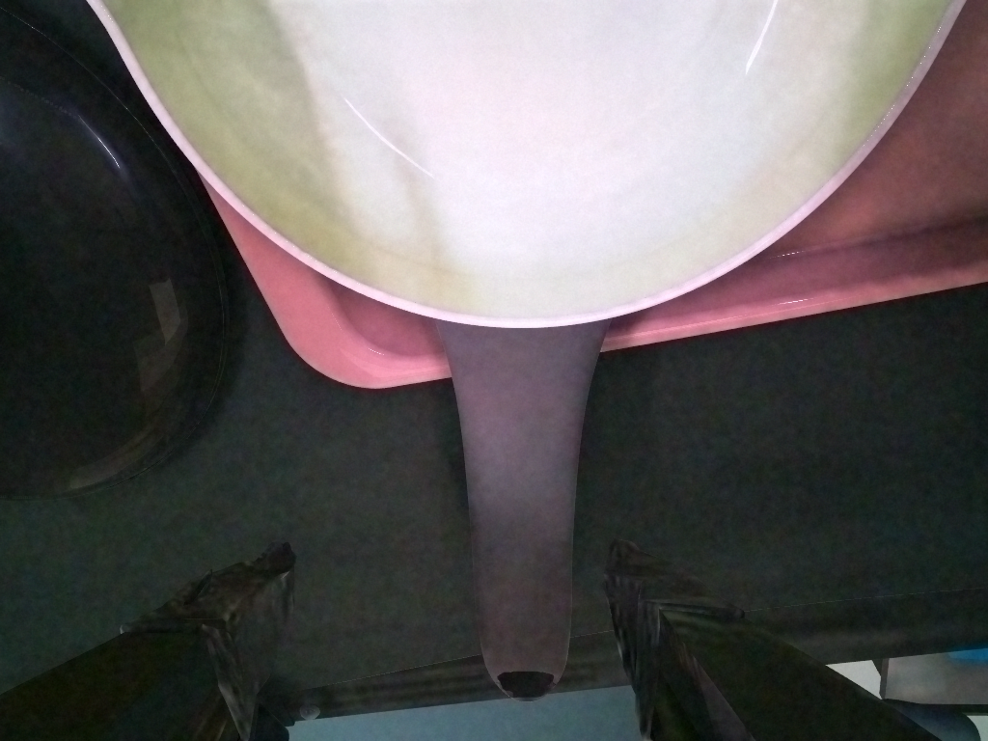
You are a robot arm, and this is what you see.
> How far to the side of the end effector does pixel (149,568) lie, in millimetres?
85 millimetres left
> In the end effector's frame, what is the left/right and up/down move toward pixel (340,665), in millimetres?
37 millimetres left, then 85 millimetres down
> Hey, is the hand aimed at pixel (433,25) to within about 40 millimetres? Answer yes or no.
No
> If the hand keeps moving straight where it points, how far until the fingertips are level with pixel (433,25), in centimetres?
~3.6 centimetres
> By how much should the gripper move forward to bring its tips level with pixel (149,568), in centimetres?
~4.6 centimetres
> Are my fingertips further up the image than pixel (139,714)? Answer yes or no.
Yes
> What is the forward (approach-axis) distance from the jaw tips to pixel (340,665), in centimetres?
~4.6 centimetres
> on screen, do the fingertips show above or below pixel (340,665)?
Above
